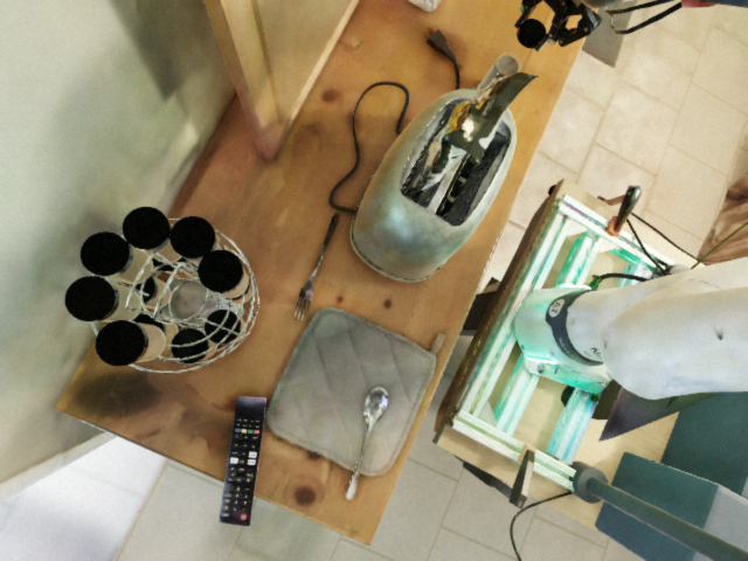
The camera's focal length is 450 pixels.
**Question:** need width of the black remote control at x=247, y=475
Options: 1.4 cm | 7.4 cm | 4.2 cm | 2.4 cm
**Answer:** 4.2 cm

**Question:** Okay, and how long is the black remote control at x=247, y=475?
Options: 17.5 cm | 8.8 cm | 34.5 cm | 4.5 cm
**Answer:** 17.5 cm

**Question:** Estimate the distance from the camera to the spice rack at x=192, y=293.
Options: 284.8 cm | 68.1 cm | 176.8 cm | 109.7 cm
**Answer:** 68.1 cm

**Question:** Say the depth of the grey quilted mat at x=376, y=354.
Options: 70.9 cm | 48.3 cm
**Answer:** 70.9 cm

